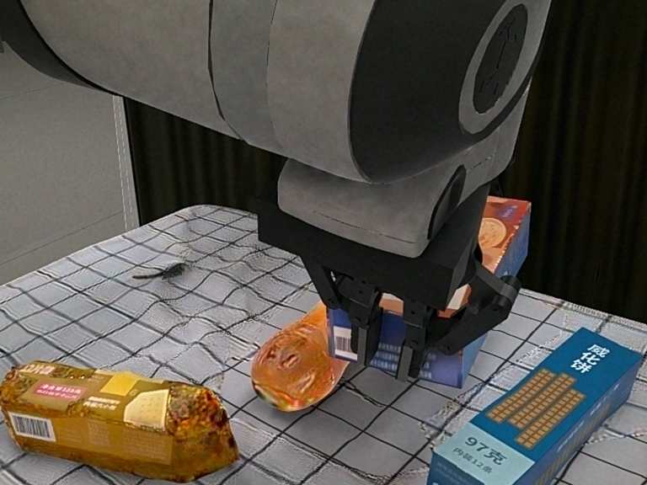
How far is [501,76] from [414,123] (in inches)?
1.57

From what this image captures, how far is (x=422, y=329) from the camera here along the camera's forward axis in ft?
1.370

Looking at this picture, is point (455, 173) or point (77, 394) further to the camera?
point (77, 394)

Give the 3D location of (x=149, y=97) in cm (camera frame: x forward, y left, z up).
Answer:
(23.7, 5.6, 4.7)

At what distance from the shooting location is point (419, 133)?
201 mm

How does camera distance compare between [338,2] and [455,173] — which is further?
[455,173]

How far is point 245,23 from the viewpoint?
19.2cm

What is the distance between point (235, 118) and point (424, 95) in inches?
2.30

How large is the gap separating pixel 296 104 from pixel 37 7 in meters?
0.095

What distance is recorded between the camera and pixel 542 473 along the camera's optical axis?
0.481m

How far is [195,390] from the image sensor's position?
1.737ft

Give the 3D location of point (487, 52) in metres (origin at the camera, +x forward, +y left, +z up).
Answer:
(0.200, -0.045, 0.052)

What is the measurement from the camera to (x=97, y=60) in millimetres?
231

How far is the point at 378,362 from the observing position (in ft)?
1.591

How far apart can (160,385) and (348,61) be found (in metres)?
0.405

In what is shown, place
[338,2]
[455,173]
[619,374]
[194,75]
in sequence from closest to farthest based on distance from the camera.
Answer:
[338,2] → [194,75] → [455,173] → [619,374]

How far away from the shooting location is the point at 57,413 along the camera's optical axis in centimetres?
53.2
